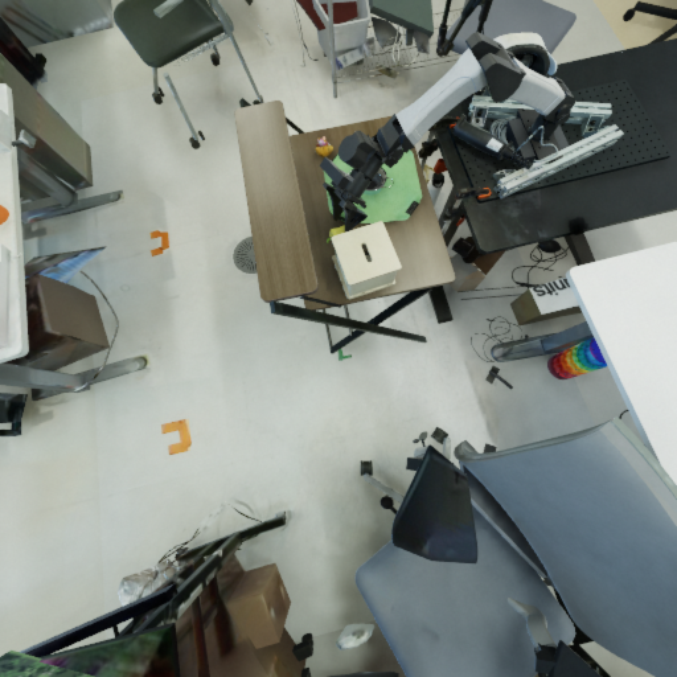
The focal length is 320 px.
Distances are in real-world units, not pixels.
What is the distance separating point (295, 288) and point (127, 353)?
1315 mm

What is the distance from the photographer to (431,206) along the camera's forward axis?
3.280ft

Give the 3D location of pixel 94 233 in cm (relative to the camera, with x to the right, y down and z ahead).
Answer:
(-141.1, -60.8, 185.5)

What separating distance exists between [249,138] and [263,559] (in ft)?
5.302

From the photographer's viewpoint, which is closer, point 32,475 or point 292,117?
point 32,475

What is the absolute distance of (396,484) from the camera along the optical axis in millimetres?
1446

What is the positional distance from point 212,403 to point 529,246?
1.831 metres

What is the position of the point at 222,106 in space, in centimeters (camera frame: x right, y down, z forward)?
(-73.9, -148.2, 204.8)

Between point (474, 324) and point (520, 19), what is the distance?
1.410 meters

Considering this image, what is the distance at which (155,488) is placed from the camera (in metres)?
1.490

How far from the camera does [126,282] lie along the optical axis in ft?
5.793

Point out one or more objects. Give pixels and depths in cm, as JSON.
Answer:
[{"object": "wooden box", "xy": [384, 271], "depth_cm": 83.4}]

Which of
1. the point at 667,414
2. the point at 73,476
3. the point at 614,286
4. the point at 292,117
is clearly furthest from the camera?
the point at 292,117

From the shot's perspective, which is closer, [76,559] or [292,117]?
[76,559]

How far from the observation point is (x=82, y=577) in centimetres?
141.2

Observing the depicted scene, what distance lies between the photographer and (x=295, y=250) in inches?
33.04

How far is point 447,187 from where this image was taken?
1821 mm

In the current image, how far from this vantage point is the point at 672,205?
3.033ft
